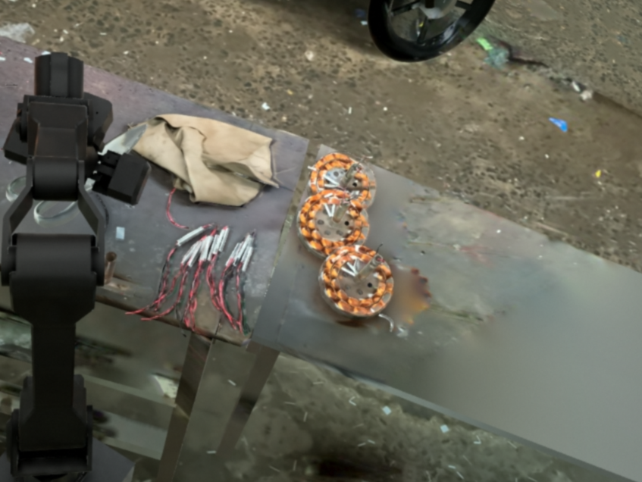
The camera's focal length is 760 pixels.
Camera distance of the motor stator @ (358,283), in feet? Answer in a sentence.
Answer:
The photo places the motor stator @ (358,283) at a depth of 3.9 ft.
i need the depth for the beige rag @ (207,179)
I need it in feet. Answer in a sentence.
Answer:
The range from the camera to the beige rag @ (207,179) is 4.0 ft.
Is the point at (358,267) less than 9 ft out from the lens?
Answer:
Yep.
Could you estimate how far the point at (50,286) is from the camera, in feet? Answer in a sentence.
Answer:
The z-distance from the camera to the point at (50,286) is 2.0 ft.
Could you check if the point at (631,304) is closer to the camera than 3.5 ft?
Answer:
Nope.
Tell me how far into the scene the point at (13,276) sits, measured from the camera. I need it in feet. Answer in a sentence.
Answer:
Along the camera's viewing axis, the point at (13,276) is 2.0 ft out.
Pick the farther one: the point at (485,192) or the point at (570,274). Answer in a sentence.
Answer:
Seen from the camera, of the point at (485,192) and the point at (570,274) the further one is the point at (485,192).
